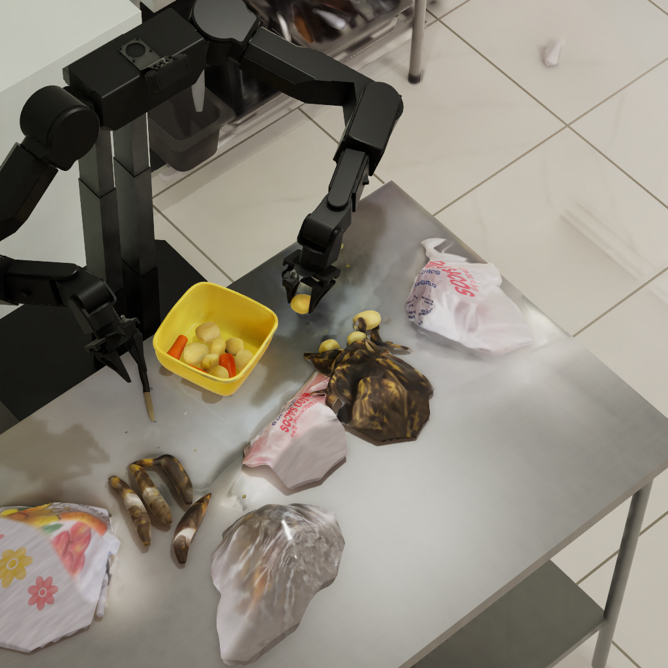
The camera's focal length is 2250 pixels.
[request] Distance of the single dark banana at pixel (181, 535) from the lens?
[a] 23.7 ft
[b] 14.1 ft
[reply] [b]
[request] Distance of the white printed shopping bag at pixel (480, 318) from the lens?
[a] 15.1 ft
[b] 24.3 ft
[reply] [a]
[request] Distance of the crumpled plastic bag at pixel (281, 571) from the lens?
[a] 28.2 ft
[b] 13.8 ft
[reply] [b]
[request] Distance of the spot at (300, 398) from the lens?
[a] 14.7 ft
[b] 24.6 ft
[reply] [a]
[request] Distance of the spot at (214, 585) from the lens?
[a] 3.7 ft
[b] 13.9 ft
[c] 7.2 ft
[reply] [b]
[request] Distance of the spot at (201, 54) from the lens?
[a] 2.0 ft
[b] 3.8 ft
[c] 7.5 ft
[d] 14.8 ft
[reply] [d]
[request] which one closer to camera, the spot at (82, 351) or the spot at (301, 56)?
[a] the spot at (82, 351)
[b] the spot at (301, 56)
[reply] [b]
